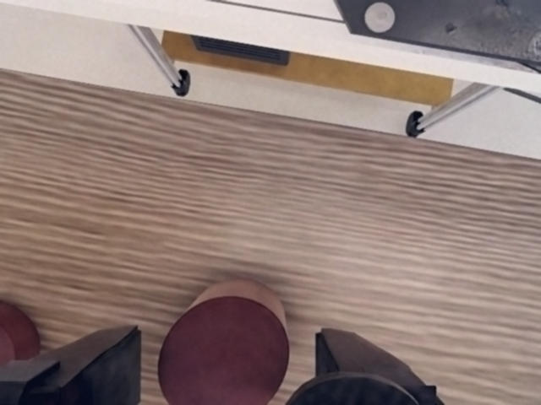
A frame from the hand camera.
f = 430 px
the surface at column 159, row 161 distance to camera: 17.0 cm
depth to the surface at column 394, row 141: 17.0 cm
the surface at column 437, row 391 depth estimate: 16.7 cm
nearer item, the dark red cylinder @ column 203, row 354 vs the surface at column 193, row 284: The dark red cylinder @ column 203, row 354
estimated depth of the surface at column 180, row 162: 17.0 cm
measured depth of the surface at column 532, row 191: 16.9 cm
the dark red cylinder @ column 203, row 354 to the surface at column 394, row 141 dist: 10.7 cm
